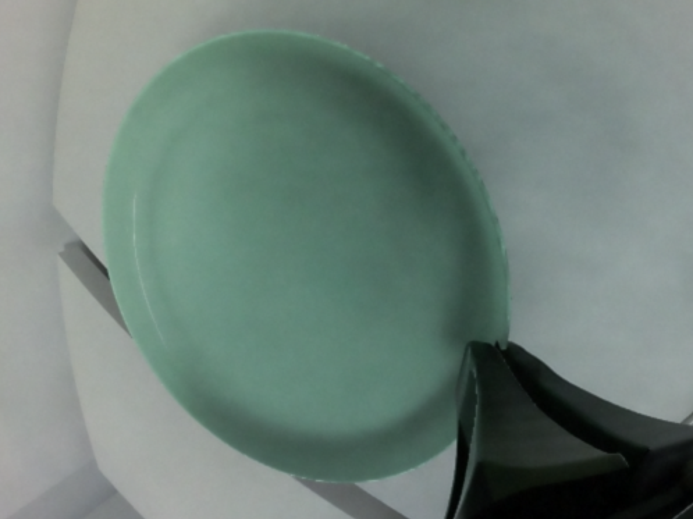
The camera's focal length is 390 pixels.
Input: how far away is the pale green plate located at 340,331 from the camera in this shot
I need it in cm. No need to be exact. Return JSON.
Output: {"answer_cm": 15}
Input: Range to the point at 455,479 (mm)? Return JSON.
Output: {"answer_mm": 88}
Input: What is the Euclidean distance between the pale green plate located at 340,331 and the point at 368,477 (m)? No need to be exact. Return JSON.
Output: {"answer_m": 0.06}
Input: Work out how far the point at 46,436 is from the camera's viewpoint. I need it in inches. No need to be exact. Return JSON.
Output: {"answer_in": 21}
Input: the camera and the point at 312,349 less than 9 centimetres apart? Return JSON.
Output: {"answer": false}
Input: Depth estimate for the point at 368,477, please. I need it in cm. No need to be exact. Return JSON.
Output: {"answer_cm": 14}
